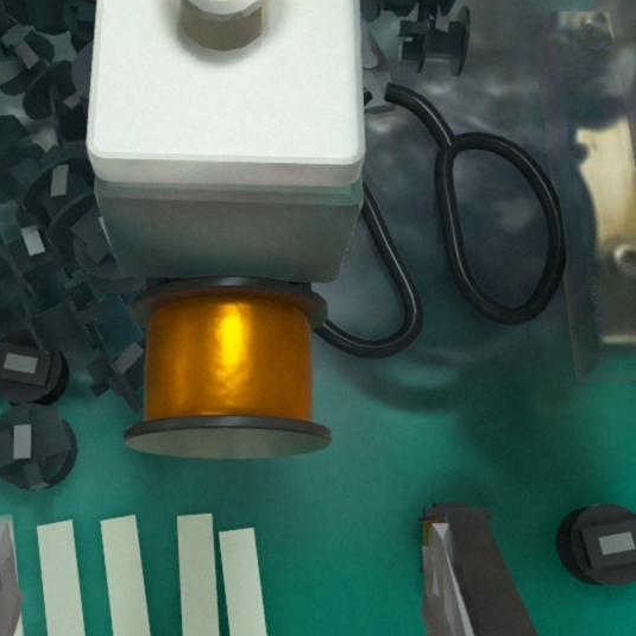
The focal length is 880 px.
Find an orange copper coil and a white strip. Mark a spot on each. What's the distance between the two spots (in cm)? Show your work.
Orange copper coil: pixel (199, 403), depth ≈ 11.1 cm
White strip: pixel (136, 630), depth ≈ 32.4 cm
Gap across the image ≈ 12.1 cm
Depth gap = 32.4 - 11.1 = 21.3 cm
Total distance = sqrt(gap across the image^2 + depth gap^2) = sqrt(12.1^2 + 21.3^2) = 24.5 cm
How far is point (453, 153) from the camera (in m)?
0.383
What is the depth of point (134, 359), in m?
0.329
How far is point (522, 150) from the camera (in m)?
0.384
